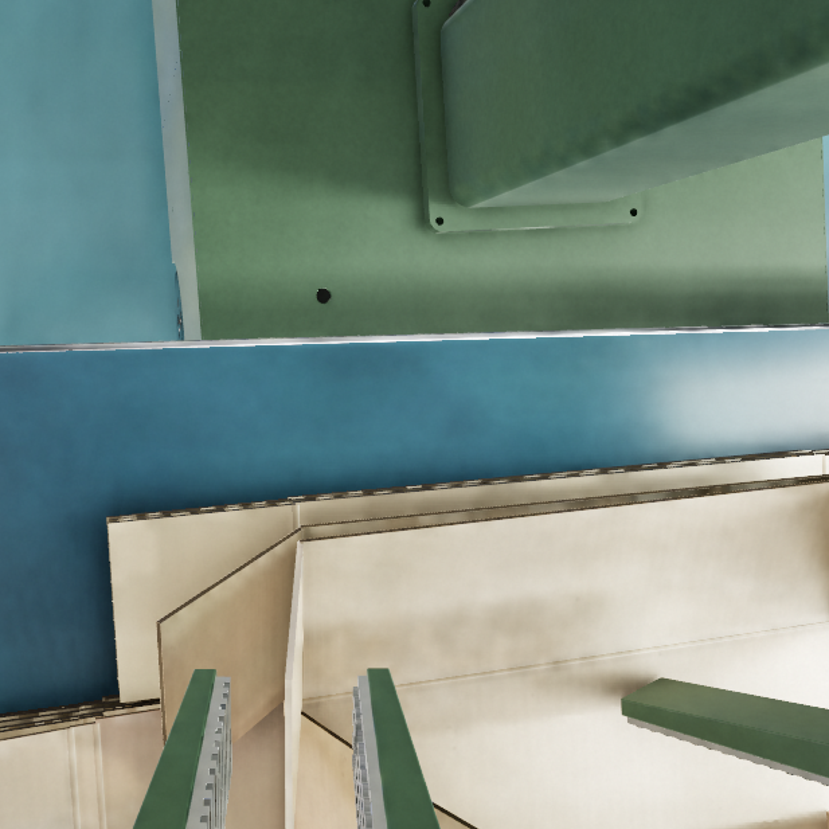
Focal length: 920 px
the surface at (215, 421) in-plane end effector correction: 23 millimeters left / 47 millimeters up
offset from gripper axis to the surface at (644, 466): 107 millimeters right / 28 millimeters up
